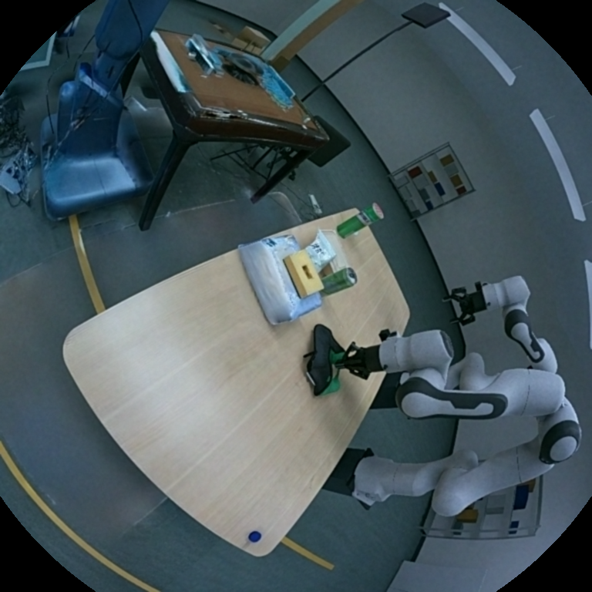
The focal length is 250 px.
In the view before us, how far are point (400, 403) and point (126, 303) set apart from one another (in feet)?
1.982

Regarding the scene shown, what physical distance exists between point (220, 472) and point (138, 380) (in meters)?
0.259

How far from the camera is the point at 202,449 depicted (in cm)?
40.9

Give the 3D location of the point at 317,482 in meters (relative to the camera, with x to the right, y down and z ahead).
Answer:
(0.063, 0.534, 0.561)

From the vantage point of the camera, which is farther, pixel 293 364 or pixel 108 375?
pixel 293 364

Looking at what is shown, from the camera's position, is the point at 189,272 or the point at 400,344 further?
the point at 400,344

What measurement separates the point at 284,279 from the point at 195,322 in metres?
0.224

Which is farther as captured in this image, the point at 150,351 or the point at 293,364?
the point at 293,364

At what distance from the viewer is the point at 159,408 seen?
0.385 meters

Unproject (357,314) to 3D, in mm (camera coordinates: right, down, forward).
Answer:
(237, 73, 931)

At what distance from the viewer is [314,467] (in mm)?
574

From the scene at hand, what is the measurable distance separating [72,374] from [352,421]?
78.3 cm

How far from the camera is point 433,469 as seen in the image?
0.524 m

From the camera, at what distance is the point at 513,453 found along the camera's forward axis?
13.80 inches

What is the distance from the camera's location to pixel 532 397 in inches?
12.34

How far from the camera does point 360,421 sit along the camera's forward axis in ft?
2.496

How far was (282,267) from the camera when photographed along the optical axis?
0.566 metres
